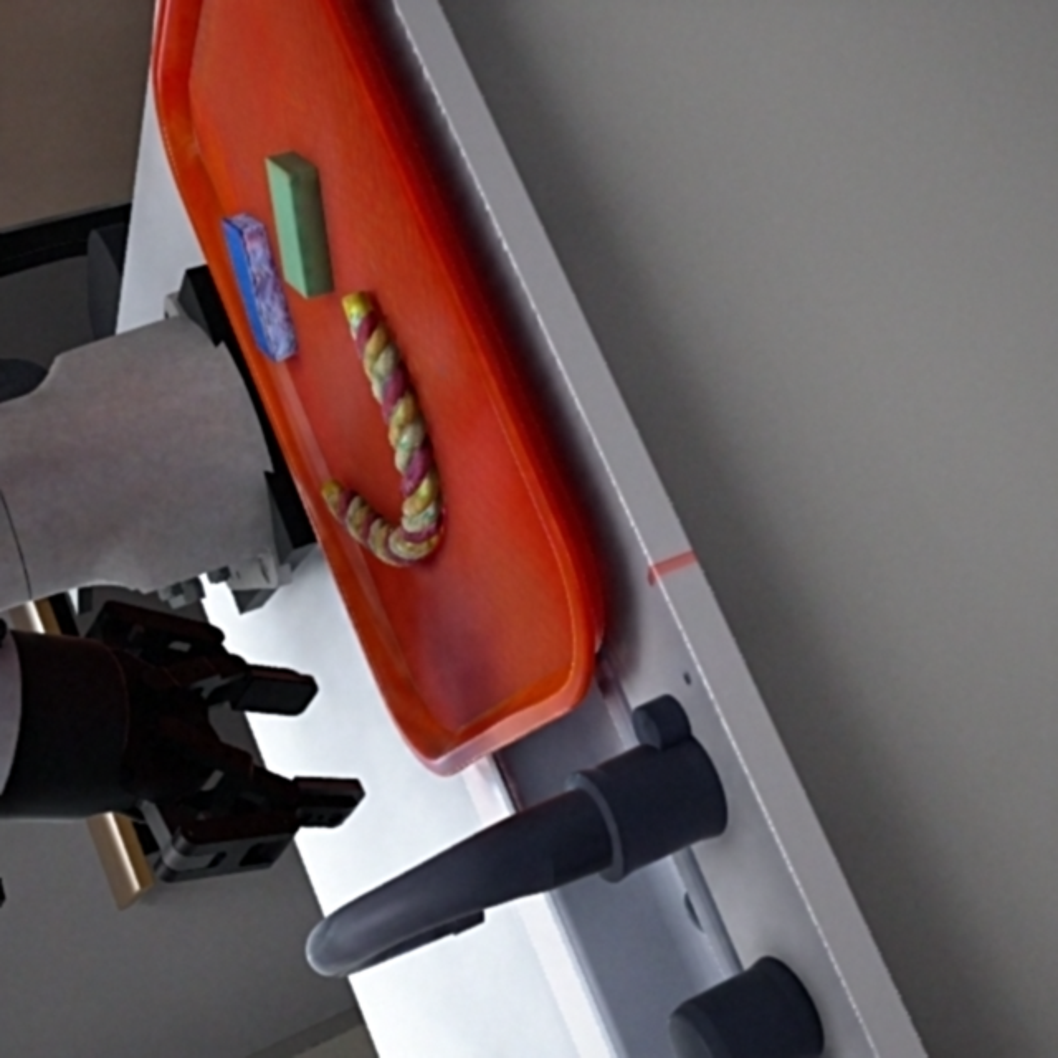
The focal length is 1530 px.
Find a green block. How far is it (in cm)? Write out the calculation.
Pixel: (296, 214)
Endpoints: (289, 152), (312, 297)
Apparent span = √((312 − 289)² + (297 − 152)²) = 147 px
Real span ≈ 6.6 cm
Depth = focal length × real span ÷ apparent span = 1530 × 6.6 ÷ 147 = 68.7 cm
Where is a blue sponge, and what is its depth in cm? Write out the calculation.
Pixel: (257, 281)
Endpoints: (240, 215), (281, 360)
Apparent span = √((281 − 240)² + (360 − 215)²) = 151 px
Real span ≈ 7.7 cm
Depth = focal length × real span ÷ apparent span = 1530 × 7.7 ÷ 151 = 78.0 cm
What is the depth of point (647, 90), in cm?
61.4
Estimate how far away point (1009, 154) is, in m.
0.66
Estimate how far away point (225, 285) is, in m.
0.83
